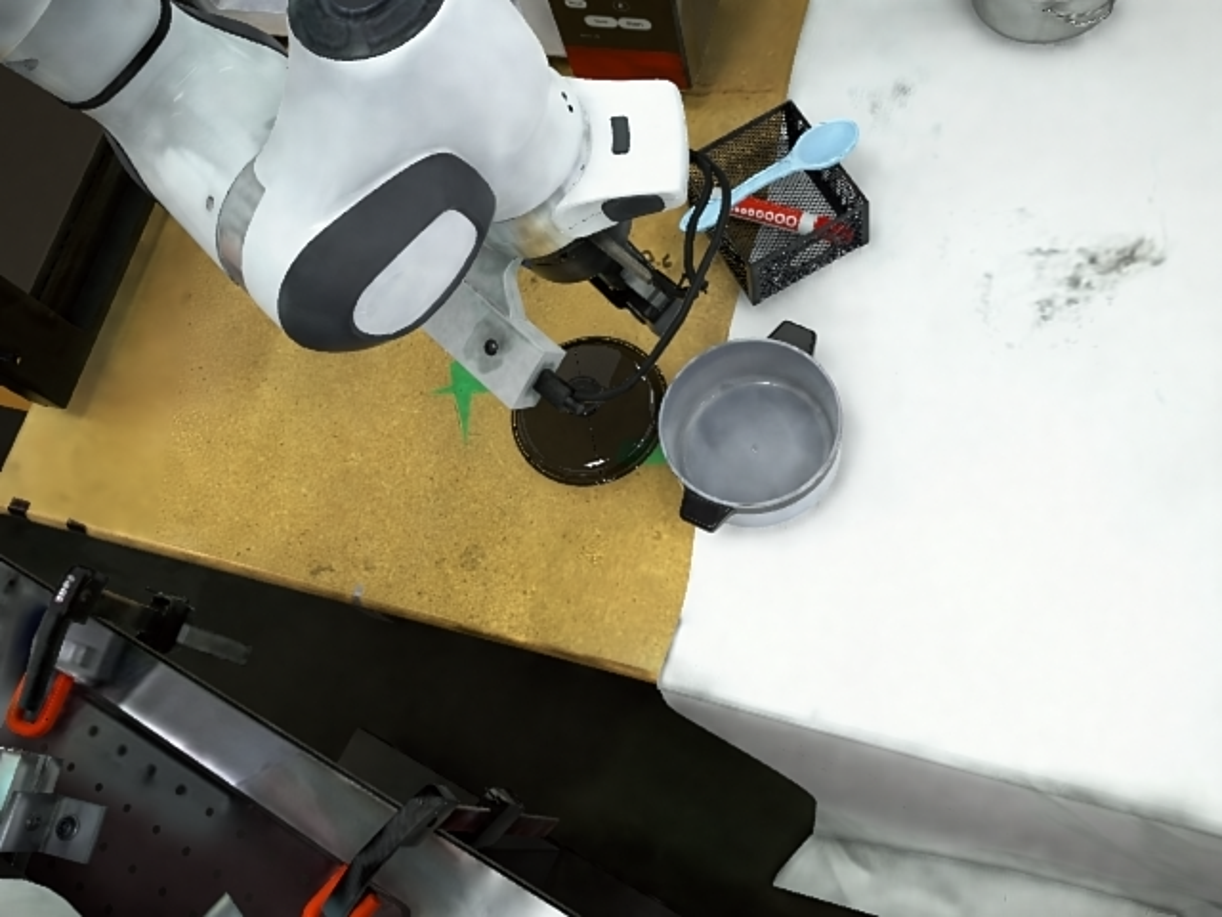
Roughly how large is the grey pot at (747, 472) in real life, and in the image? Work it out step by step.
True size ~ 13.3 cm
Opposite edges: (721, 343), (781, 523)
Size in the image = sqrt((781 - 721)**2 + (523 - 343)**2) = 190 px
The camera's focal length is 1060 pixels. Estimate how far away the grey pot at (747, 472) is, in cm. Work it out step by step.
Distance from the camera = focal length * true size / size in the image = 1060 * 13.3 / 190 = 74.2 cm
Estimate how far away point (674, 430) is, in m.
0.769
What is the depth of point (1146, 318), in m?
0.751
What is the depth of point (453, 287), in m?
0.490
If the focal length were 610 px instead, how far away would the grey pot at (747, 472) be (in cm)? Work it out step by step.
Distance from the camera = focal length * true size / size in the image = 610 * 13.3 / 190 = 42.7 cm
